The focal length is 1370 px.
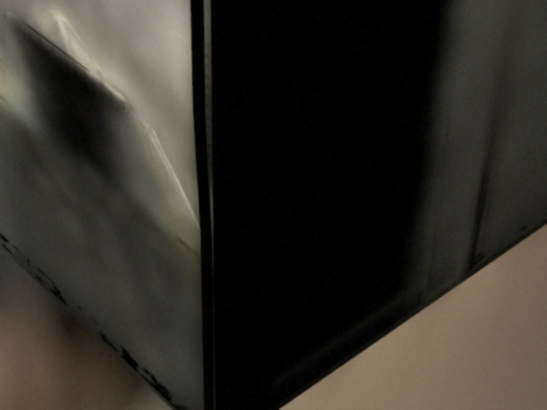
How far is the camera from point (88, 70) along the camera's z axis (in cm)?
395.4
